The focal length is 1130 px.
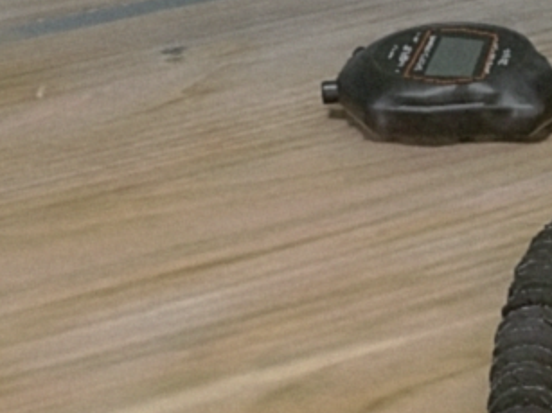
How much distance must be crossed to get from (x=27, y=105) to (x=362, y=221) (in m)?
0.142

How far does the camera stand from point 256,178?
1.043 feet

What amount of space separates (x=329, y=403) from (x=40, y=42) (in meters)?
0.246

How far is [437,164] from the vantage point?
12.33 inches

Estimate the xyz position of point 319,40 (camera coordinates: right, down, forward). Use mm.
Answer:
(16, -59, 404)

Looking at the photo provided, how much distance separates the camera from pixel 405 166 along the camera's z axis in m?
0.314

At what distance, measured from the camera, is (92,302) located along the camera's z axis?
0.273 metres

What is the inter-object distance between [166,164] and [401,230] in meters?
0.081

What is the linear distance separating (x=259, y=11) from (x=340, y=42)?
0.161 feet

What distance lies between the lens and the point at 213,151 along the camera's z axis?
336 millimetres

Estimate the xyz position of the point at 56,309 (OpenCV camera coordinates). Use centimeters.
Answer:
(-5.1, 2.4, 27.2)

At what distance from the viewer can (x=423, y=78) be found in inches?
12.76

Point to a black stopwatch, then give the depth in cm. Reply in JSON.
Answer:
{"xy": [450, 99], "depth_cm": 31.6}

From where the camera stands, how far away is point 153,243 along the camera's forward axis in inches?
11.56

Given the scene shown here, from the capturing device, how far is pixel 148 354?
25.2 centimetres
